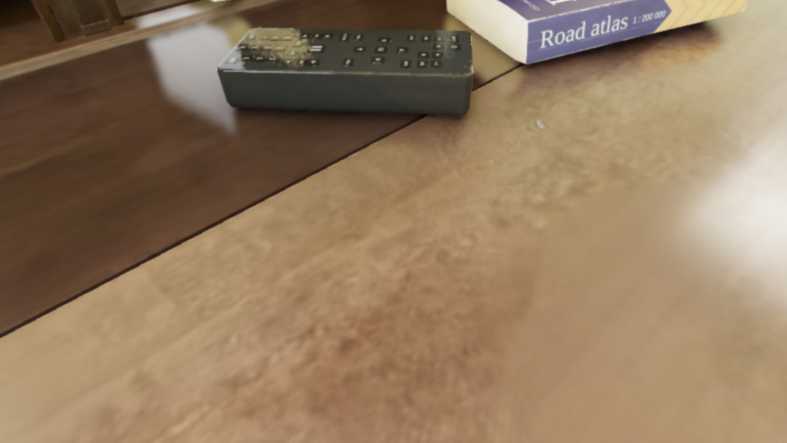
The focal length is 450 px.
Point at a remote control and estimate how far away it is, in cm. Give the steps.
Pixel: (311, 80)
Edges: (217, 67), (472, 73)
Size in pixels = sqrt((472 - 217)**2 + (73 - 67)**2) = 255 px
True size ~ 13.5 cm
Depth = focal length * true size / size in pixels = 450 * 13.5 / 255 = 23.8 cm
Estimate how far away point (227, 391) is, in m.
0.143
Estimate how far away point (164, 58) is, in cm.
31.2
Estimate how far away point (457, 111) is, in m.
0.238
